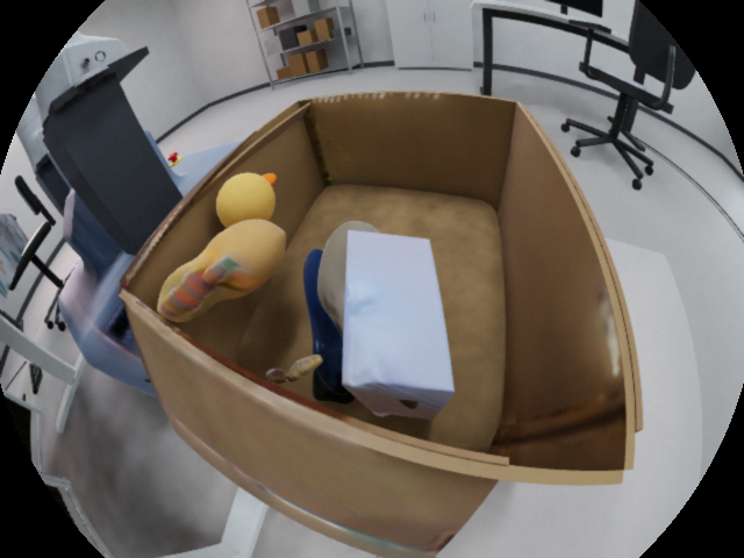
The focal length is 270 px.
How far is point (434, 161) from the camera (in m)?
0.458
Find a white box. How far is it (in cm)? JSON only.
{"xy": [383, 299], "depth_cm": 17.0}
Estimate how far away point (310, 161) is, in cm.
53.0
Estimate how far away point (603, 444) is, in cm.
8.3
